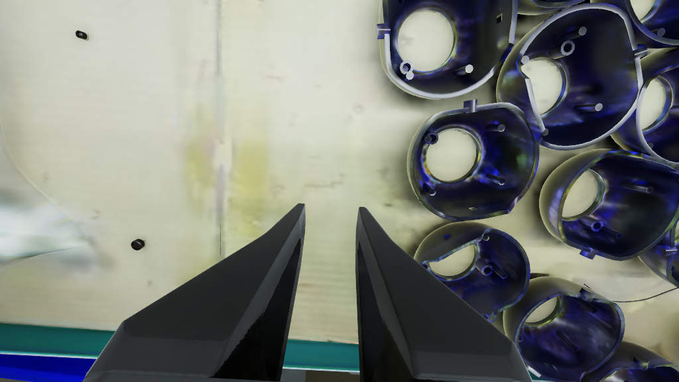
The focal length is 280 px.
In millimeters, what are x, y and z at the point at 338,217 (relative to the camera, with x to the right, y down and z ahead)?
(-1, 18, 185)

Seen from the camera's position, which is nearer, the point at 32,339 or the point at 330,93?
the point at 330,93

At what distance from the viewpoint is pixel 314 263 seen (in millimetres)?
194

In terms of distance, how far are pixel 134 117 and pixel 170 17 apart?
6.2 centimetres

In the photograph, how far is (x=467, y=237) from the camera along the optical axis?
152 millimetres

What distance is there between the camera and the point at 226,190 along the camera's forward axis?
0.180m

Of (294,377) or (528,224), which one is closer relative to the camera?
(528,224)

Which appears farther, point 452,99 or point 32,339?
point 32,339

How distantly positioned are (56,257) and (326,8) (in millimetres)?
243

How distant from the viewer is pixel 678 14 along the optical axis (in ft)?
0.483

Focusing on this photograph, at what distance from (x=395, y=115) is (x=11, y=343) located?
0.333m

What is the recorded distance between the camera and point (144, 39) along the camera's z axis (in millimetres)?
158

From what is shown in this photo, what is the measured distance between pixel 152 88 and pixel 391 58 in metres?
0.142

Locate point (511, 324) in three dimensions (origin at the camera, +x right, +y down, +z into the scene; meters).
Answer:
(0.109, 0.085, 0.175)

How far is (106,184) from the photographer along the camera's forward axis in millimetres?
179

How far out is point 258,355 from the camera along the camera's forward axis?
0.063 m

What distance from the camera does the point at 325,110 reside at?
6.62 inches
